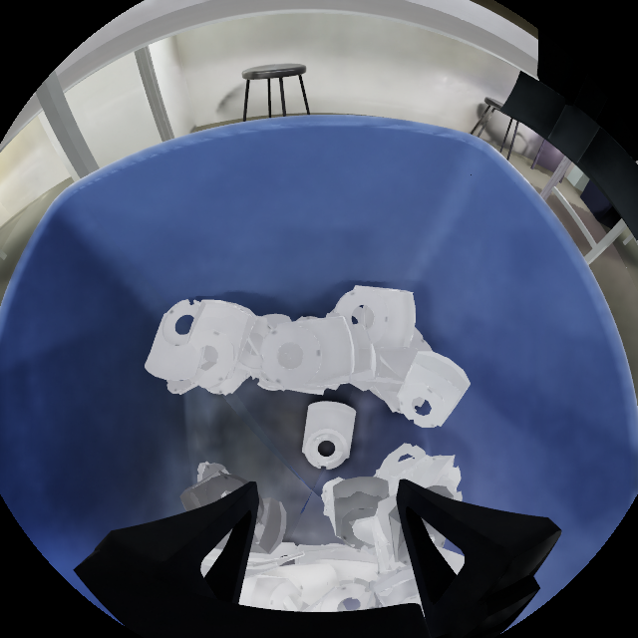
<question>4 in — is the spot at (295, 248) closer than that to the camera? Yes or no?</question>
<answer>No</answer>
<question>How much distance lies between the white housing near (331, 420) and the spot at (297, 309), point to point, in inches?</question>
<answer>~6.0 in</answer>
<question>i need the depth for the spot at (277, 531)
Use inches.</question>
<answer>~6.3 in</answer>
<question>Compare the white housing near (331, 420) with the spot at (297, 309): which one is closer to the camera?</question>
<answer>The white housing near (331, 420)</answer>
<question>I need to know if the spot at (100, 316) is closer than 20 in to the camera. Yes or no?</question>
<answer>Yes</answer>
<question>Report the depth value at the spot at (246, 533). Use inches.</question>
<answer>~2.9 in</answer>
